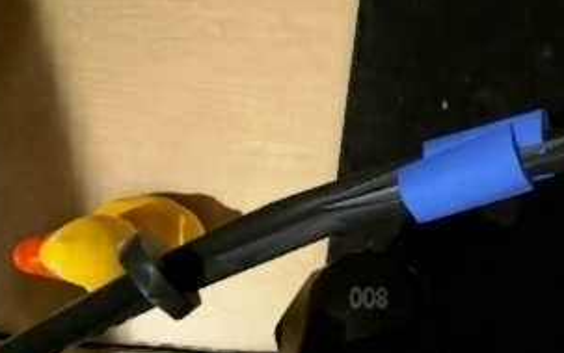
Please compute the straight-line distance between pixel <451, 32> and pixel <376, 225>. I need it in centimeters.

12.6 centimeters

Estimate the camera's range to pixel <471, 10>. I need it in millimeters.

262 millimeters

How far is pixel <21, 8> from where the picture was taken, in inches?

12.4 inches

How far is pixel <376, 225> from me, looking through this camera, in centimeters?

25.1 centimeters

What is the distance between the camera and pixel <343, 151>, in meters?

0.262 meters

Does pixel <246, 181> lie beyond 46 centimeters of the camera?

No

